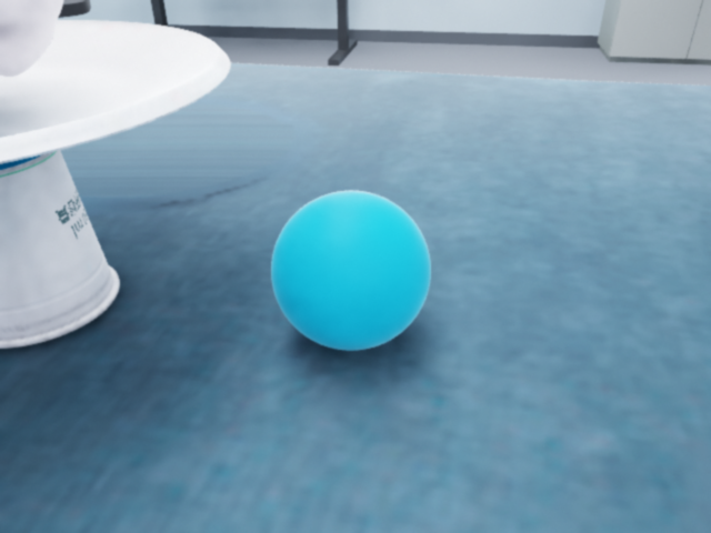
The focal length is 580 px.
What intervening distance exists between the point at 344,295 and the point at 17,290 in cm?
13.6

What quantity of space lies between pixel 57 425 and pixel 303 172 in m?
0.24

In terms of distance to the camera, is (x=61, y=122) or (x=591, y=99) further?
(x=591, y=99)

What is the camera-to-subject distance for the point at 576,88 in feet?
1.86

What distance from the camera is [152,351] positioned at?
0.24 m

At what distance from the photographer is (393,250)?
20.5cm

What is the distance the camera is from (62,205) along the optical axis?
0.24m

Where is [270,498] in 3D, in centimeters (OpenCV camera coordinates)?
(-2.6, 7.2, 18.1)

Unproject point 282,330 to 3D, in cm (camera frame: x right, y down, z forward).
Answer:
(-3.1, 2.8, 25.1)

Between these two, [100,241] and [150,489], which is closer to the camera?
[150,489]

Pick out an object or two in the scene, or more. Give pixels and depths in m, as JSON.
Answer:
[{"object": "bright blue ball", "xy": [361, 284], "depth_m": 0.201}]

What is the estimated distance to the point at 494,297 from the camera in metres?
0.27

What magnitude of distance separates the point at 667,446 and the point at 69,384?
8.58 inches

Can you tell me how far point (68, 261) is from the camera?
0.24 m

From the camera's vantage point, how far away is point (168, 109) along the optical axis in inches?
7.15

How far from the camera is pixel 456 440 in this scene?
0.654 ft

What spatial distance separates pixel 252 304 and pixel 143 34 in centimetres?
14.3

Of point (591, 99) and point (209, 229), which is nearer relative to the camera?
point (209, 229)
